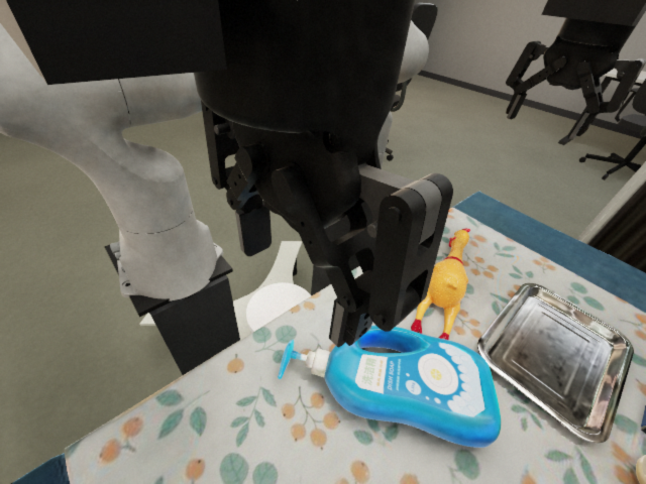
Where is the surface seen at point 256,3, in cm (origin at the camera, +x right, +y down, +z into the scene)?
(-1.6, -5.7, 7.0)

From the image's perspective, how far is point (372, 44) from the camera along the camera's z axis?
81mm

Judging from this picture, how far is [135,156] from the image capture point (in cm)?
37.0

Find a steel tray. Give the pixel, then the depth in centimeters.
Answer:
(593, 393), 45.1 centimeters

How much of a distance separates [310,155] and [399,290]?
59 mm

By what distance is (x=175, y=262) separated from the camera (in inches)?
18.85

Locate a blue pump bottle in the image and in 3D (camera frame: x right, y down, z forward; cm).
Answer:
(417,385), at (12.2, 18.6, 37.8)

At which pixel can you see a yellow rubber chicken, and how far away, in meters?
[439, 293], 0.527 meters

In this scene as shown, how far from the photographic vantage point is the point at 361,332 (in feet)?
0.513

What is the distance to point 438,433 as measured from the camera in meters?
0.362

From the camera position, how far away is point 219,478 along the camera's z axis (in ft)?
1.114

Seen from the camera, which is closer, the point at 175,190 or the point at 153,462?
the point at 153,462

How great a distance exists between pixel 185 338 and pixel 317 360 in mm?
314

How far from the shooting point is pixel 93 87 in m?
0.297

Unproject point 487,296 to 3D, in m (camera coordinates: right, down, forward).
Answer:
(0.327, 0.110, 0.583)

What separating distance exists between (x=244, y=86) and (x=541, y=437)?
0.550 m

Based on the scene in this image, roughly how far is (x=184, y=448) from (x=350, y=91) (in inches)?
17.31

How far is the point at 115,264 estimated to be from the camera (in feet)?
1.817

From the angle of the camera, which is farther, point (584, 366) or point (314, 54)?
point (584, 366)

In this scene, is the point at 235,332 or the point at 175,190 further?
the point at 235,332
